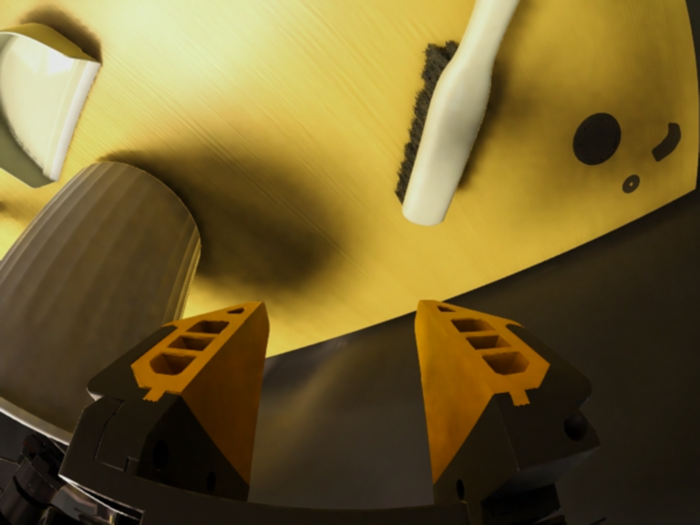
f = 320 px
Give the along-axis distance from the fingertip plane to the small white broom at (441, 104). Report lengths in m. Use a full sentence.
The approach-axis offset between the TCP and the small white broom at (441, 104) is 0.12 m.
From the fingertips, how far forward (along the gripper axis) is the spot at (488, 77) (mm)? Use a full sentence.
The axial distance from the jaws to the spot at (488, 77) is 106 mm.
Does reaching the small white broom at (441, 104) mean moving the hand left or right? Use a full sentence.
The small white broom at (441, 104) lies to the gripper's right.
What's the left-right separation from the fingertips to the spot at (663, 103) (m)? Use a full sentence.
For the fingers to line up with the spot at (663, 103), the hand should shift 0.31 m right.
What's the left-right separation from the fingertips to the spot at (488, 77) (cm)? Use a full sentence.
The sideways correction needed to align the end effector with the spot at (488, 77) is 9 cm right.
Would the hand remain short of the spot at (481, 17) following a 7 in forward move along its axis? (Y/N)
N
